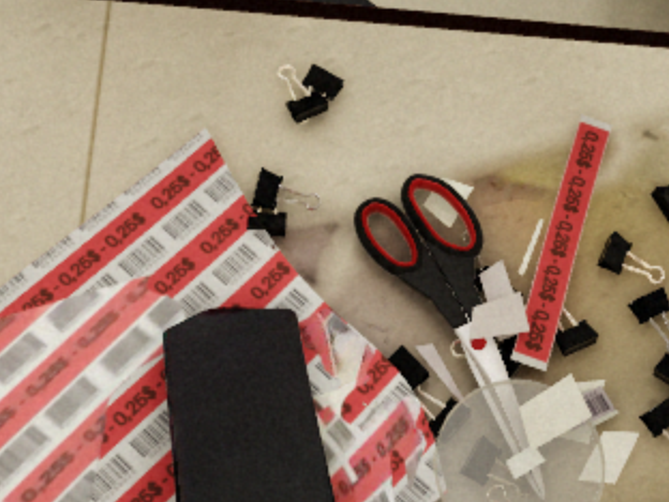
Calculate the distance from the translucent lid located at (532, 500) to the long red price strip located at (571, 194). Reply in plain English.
My estimate is 222 millimeters.
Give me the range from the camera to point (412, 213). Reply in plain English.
I'd say 891 millimeters.
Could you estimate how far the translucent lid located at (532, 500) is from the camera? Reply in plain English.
The depth is 817 millimeters.
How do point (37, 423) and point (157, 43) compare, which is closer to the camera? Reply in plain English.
Point (37, 423) is closer.
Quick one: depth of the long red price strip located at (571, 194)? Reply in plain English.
Around 930 millimeters.
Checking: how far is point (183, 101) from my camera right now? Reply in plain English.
Maybe 930 millimeters.
